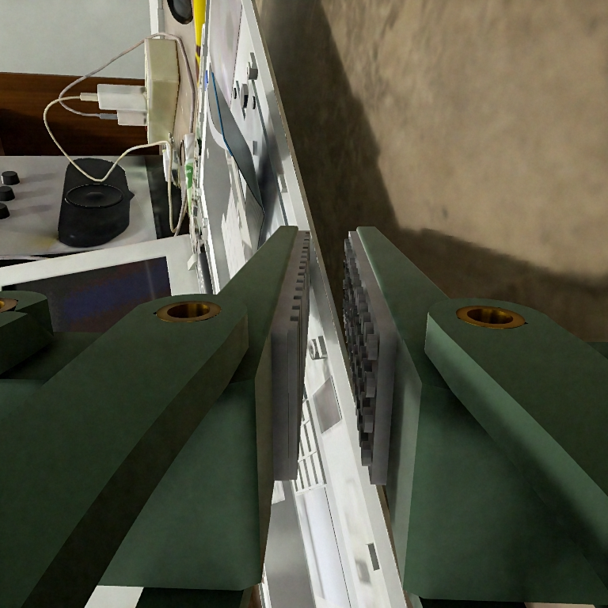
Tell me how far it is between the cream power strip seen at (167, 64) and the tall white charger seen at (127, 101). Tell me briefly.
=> Looks like 10.8 cm.
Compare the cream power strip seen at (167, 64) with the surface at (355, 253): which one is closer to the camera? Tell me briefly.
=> Pretty sure it's the surface at (355, 253).
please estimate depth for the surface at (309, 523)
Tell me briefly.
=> Roughly 15.1 cm from the viewpoint.
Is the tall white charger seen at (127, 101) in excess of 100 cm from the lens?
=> nope
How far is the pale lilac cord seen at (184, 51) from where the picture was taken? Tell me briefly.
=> Roughly 52.5 cm.
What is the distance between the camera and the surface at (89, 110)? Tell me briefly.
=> The camera is 108.5 cm from the surface at (89, 110).
